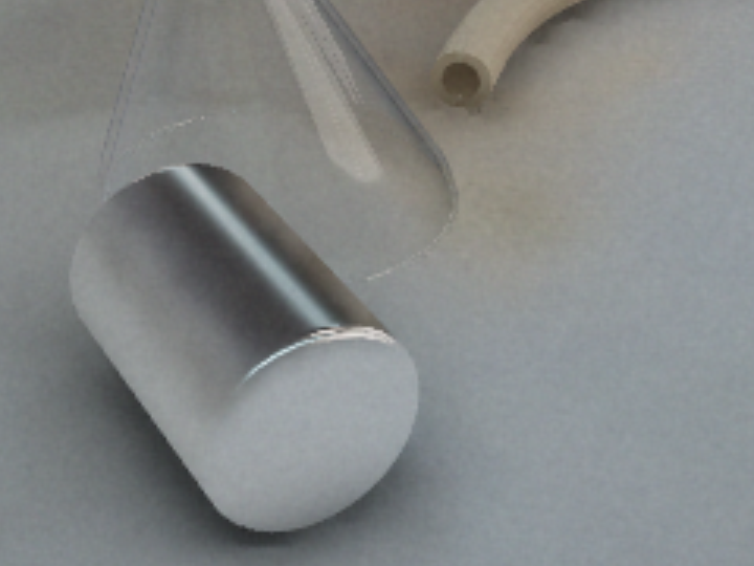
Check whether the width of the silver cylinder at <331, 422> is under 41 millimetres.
yes

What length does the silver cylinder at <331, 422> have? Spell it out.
thirty-three millimetres

